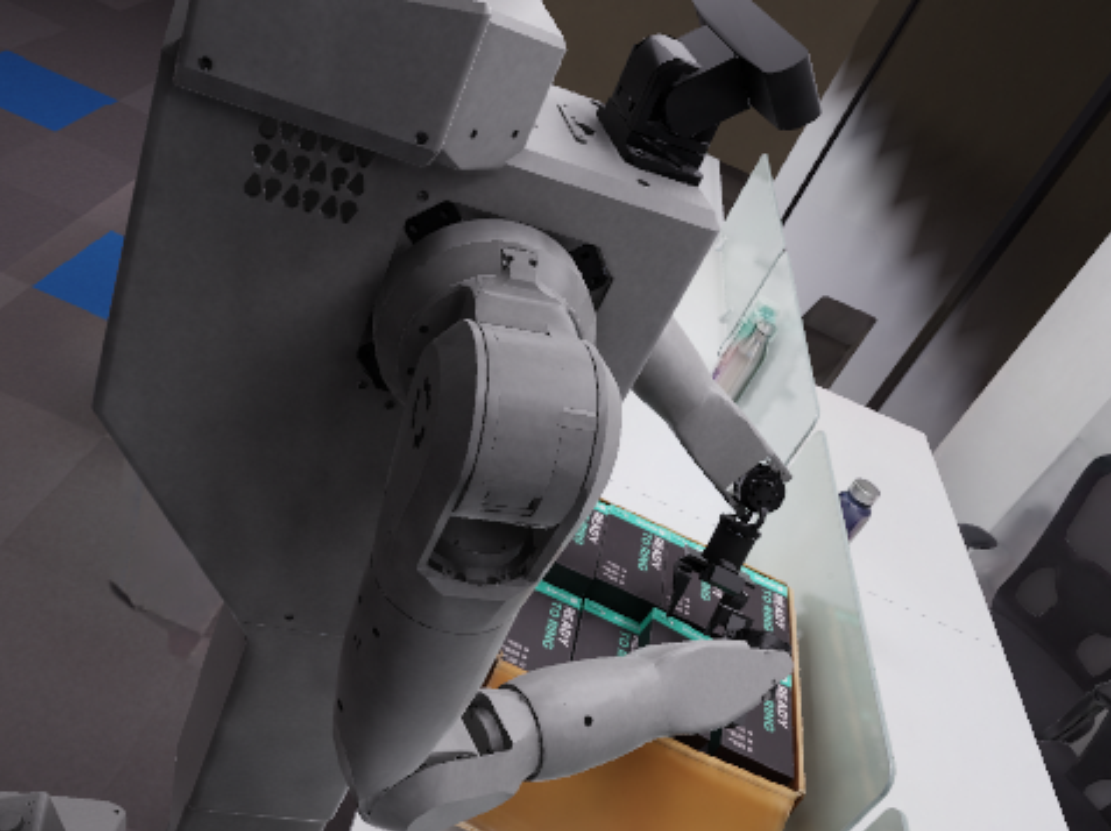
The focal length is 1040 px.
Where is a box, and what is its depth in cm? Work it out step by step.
Location: (634, 578)
Edges: (598, 555), (663, 573)
Apparent size = sqrt((663 - 598)^2 + (573 - 555)^2) = 67 px
Real size: about 10.8 cm
Depth = focal length * real size / apparent size = 1040 * 10.8 / 67 = 167.6 cm
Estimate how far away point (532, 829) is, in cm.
131.5
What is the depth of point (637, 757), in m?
1.328
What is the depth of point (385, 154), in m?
0.631
